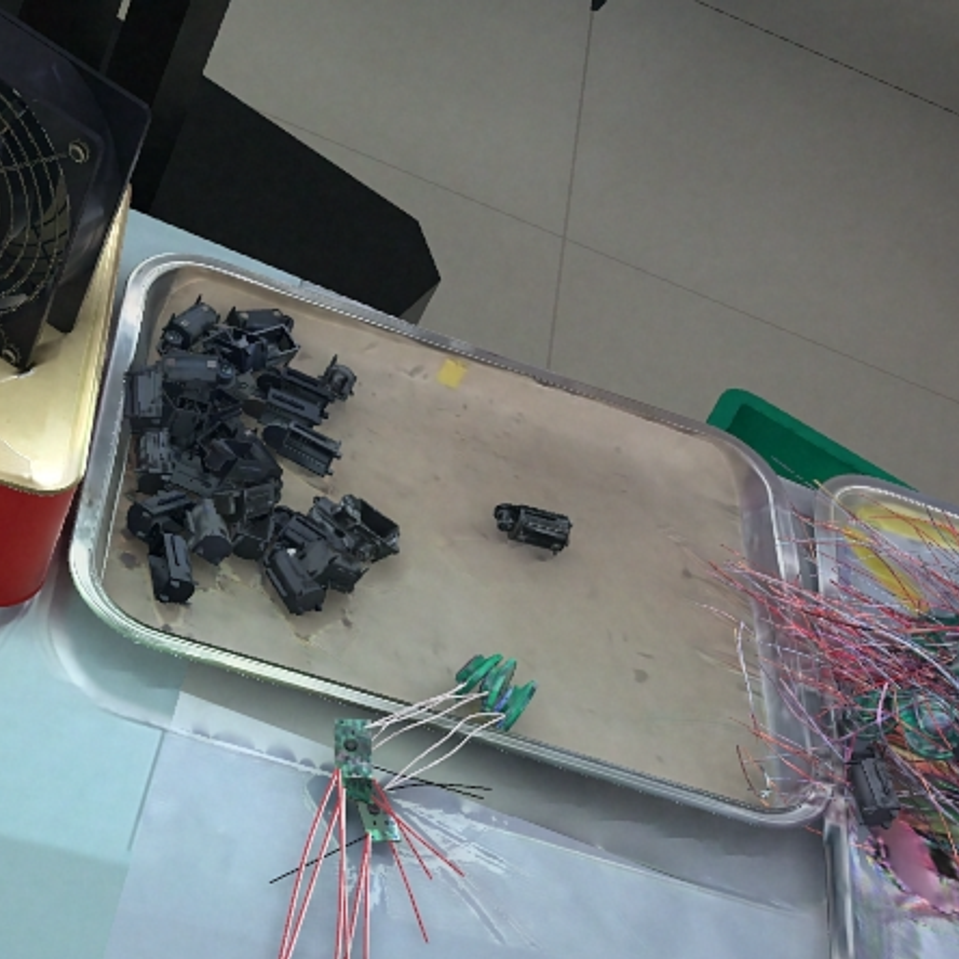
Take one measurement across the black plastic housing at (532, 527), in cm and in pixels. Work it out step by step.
Real span: about 3.5 cm
Edge pixels: (496, 519), (567, 536)
Span in pixels = sqrt((567 - 496)^2 + (536 - 519)^2) = 73 px
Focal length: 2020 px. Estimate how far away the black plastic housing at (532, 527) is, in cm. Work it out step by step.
Depth = focal length * real span / span in pixels = 2020 * 3.5 / 73 = 96.8 cm
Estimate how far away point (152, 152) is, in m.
1.766
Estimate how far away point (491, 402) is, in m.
1.011
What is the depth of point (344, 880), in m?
0.770
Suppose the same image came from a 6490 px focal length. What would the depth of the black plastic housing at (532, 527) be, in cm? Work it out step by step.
Depth = focal length * real span / span in pixels = 6490 * 3.5 / 73 = 311.2 cm
